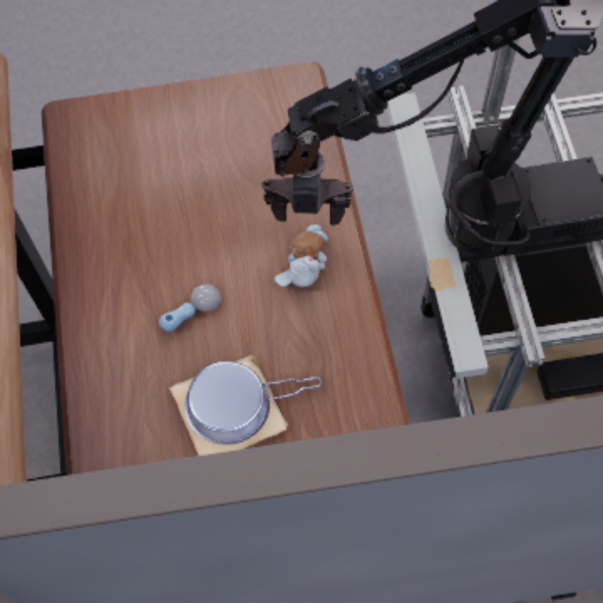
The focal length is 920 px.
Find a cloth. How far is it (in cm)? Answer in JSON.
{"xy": [275, 414], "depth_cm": 106.4}
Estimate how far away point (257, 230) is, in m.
1.191
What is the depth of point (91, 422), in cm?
106.9
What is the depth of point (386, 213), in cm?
195.2
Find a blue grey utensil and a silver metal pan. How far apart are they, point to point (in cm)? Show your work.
Blue grey utensil: at (208, 300), depth ≈ 112.4 cm
Silver metal pan: at (237, 406), depth ≈ 104.0 cm
Offset across the image ≈ 12.7 cm
Depth offset = 112.4 - 104.0 = 8.4 cm
Distance = √(offset across the image² + depth offset²) = √(12.7² + 8.4²) = 15.2 cm
